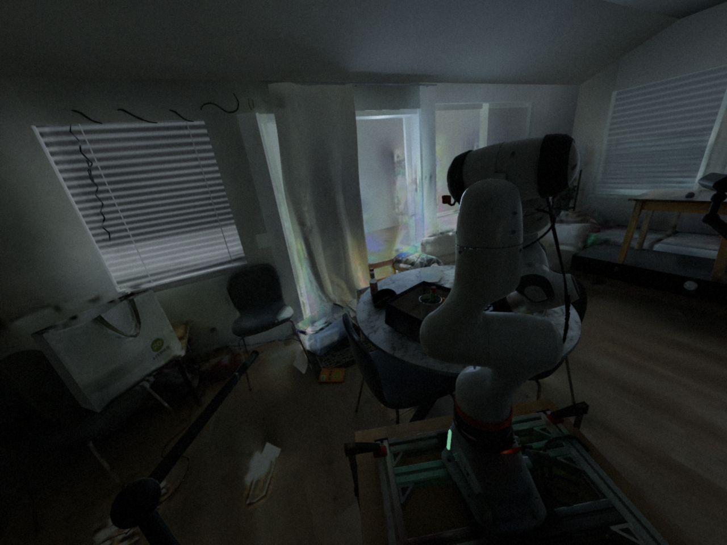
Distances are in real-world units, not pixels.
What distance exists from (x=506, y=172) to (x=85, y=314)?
1.987m

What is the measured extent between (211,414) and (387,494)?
43.0 centimetres

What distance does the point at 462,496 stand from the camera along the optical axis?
555 mm

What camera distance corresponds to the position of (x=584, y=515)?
526 mm

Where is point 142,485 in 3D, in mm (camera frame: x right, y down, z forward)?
(-315, 304, 369)

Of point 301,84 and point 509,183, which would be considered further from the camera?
point 301,84

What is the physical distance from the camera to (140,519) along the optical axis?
35.4cm

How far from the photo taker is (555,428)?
0.683m

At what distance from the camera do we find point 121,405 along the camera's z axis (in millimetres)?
1371

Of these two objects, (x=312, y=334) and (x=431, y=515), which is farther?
(x=312, y=334)

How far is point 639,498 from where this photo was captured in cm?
56.1

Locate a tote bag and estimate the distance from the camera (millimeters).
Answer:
(125, 344), 1373 millimeters

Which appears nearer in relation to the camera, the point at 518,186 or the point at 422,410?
the point at 518,186

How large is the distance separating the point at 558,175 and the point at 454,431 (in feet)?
1.854

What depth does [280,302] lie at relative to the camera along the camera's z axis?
2.245 m

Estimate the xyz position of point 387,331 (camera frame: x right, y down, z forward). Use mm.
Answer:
(111, 271, 1192)

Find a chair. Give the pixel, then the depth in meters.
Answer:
(251, 289), 2.174 meters

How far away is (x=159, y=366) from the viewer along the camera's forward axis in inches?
61.20

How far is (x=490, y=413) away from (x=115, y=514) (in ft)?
2.007
